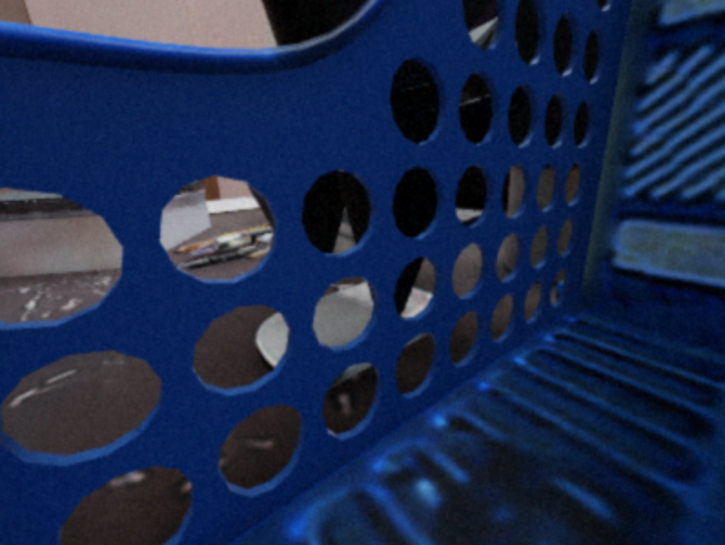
Input: Please report the distance between the lens and the spot at pixel (367, 119). Roughly is fine. Spell it out.
Output: Three inches
Input: Between the spot at pixel (416, 225) and the spot at pixel (408, 55), which is nearer the lens?
Output: The spot at pixel (408, 55)
Input: Estimate how far from the lens the spot at pixel (707, 71) is. Roughly is fine. Spell it out.
Output: Five inches
Input: Tell me the distance from the viewpoint to the spot at pixel (219, 516). Roughly is fine. Spell it out.
Output: Three inches
Input: How much distance separates the camera from the spot at pixel (689, 181)? Roughly is fine. Spell it out.
Output: Six inches
Input: What depth does the camera see the spot at pixel (370, 250) at? Roughly is fine. Spell it out.
Output: Four inches
